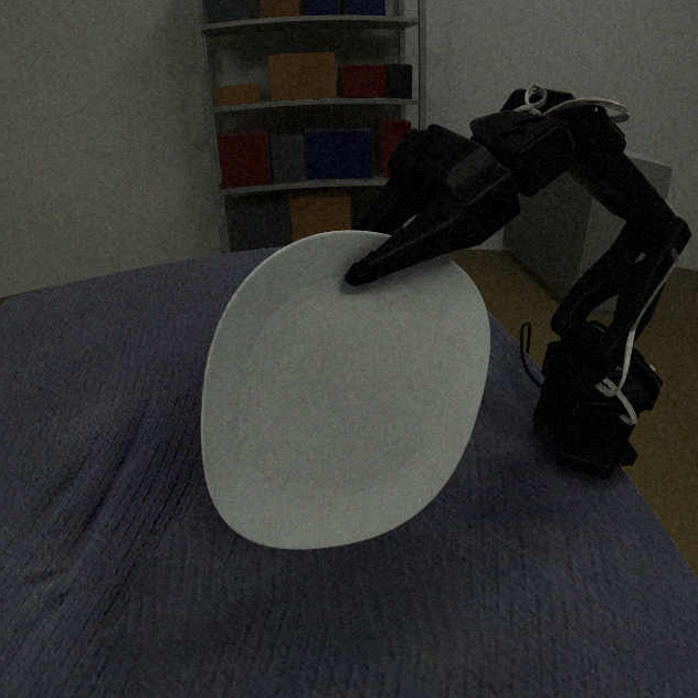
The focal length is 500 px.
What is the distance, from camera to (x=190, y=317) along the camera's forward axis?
682 mm

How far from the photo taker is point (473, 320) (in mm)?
316

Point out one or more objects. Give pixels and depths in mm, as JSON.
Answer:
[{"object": "white plate", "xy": [356, 425], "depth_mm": 307}]

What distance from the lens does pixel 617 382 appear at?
430 mm

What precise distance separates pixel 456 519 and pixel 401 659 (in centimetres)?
13.2

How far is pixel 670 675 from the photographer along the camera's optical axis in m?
0.248

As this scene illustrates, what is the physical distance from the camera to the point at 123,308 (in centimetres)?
72.3

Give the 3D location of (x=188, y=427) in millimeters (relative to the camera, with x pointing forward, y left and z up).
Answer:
(472, 160, -76)

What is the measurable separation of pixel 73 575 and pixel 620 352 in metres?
0.463

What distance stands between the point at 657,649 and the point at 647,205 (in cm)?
31.3

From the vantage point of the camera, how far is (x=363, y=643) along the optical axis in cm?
28.3

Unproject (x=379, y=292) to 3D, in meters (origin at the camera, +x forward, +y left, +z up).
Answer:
(0.282, -0.017, 0.032)

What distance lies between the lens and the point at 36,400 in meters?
0.520

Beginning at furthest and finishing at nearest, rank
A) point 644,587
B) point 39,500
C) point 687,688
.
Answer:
point 39,500
point 644,587
point 687,688

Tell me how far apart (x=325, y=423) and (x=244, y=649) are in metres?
0.160

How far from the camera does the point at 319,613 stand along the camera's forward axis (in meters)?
0.302

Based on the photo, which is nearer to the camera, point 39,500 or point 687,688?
point 687,688

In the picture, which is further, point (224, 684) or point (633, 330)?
point (633, 330)
